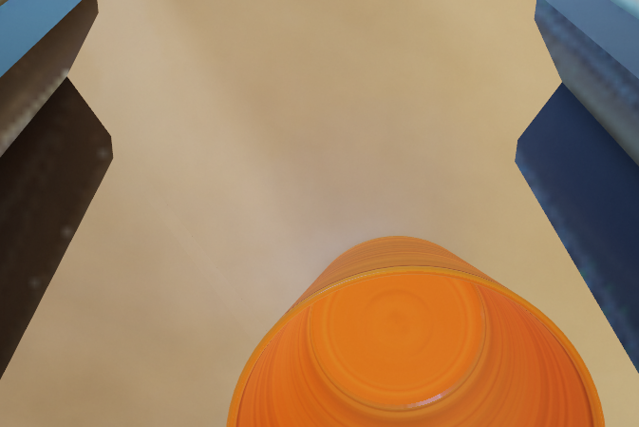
[request] How far is the surface at (586, 314) in front of your fingers, counting only the gripper's forward direction?
A) 17.4 cm B) 10.3 cm
[reply] B
[request] How far is the surface at (552, 252) in front of your fingers, counting only the gripper's forward direction?
A) 5.6 cm B) 1.5 cm C) 2.9 cm D) 11.0 cm
[reply] D
[request] am i left of the surface at (552, 252)
A) No B) Yes
[reply] B
